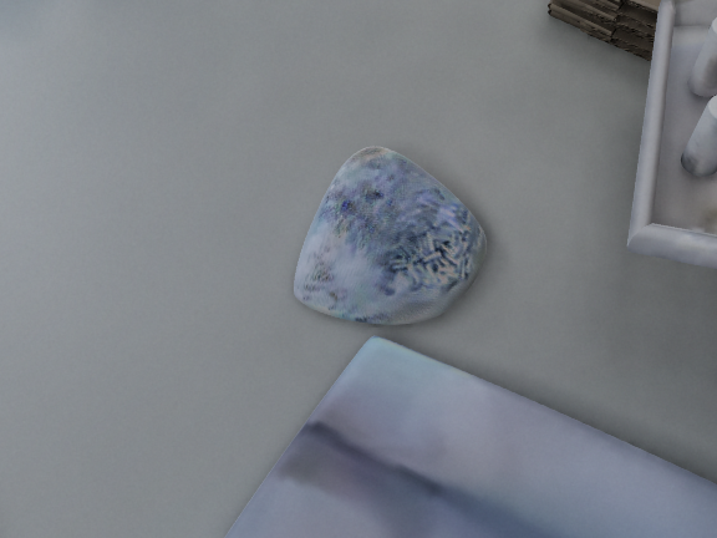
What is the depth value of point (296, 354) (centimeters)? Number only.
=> 62.0
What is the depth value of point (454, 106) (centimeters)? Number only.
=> 76.6
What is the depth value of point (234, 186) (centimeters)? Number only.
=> 74.8
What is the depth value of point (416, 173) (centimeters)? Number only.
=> 65.5
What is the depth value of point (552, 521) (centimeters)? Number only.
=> 46.8
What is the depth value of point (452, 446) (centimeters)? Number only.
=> 51.5
